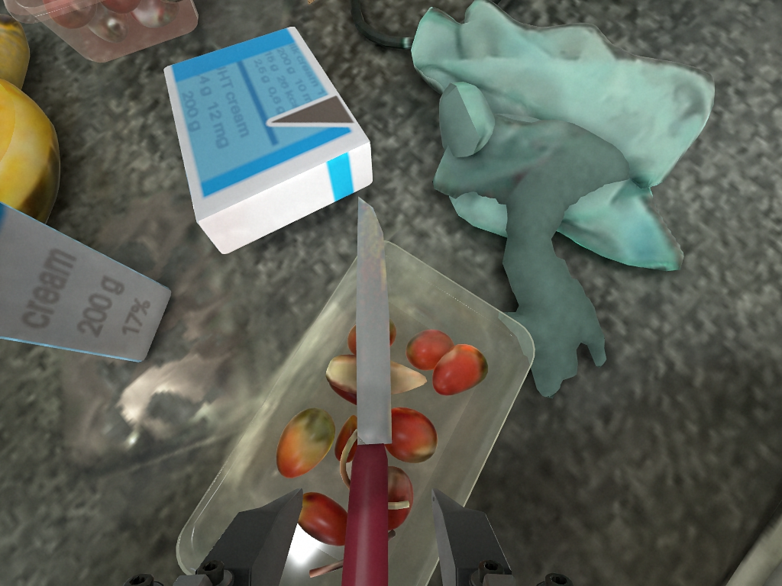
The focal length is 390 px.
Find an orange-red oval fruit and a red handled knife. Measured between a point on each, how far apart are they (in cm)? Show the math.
Orange-red oval fruit: pixel (295, 462), depth: about 16.6 cm
Red handled knife: pixel (371, 455), depth: about 14.7 cm
Gap in the image plane: about 3.5 cm
Depth gap = 16.6 - 14.7 = 1.9 cm
Total distance = sqrt(gap in the image plane^2 + depth gap^2) = sqrt(3.5^2 + 1.9^2) = 4.0 cm
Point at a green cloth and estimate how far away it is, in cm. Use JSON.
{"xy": [557, 89], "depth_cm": 19.6}
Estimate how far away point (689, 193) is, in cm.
22.0
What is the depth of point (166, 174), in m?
0.224
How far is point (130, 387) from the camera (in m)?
0.194
